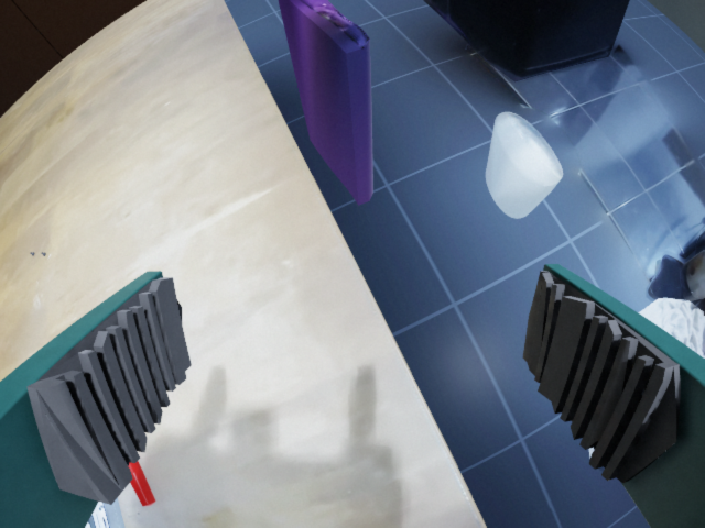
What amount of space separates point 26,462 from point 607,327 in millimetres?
86

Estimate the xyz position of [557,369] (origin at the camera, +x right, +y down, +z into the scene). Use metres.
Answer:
(0.041, 0.021, 0.062)

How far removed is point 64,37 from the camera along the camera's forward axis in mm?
1044

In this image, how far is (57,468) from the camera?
0.032 m

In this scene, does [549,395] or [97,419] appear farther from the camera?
[549,395]

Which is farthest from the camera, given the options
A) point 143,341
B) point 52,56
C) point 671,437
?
point 52,56

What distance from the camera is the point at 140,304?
61mm

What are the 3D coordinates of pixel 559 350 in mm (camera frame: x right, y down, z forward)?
(41, 17, 62)

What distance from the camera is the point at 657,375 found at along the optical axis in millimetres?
36

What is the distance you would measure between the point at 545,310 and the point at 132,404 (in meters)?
0.082

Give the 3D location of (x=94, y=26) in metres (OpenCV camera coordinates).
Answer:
(-1.158, -1.064, 1.092)

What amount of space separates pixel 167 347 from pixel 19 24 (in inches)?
75.35

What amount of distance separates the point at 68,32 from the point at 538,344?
6.353 feet

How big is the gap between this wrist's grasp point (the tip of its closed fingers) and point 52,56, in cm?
196.9

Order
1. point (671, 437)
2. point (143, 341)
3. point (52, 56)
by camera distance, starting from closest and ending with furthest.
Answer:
point (671, 437) < point (143, 341) < point (52, 56)

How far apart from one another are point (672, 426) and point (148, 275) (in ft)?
0.320

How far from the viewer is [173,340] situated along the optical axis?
0.071 metres

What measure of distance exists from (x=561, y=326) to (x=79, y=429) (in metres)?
0.083

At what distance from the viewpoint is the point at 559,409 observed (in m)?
0.061

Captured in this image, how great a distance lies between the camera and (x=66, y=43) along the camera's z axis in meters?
1.073

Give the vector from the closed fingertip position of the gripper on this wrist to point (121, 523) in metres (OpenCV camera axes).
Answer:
(-0.185, 0.194, 0.119)

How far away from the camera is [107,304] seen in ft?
0.183

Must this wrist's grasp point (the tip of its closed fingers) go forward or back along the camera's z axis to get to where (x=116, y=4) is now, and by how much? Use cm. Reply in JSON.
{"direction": "forward", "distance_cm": 98.8}

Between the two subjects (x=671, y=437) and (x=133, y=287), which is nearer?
(x=671, y=437)

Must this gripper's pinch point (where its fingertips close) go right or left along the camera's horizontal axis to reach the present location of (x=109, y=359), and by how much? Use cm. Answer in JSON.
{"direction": "left", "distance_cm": 3.9}

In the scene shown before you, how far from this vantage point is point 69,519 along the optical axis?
3.2 centimetres

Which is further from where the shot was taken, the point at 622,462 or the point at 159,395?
the point at 159,395
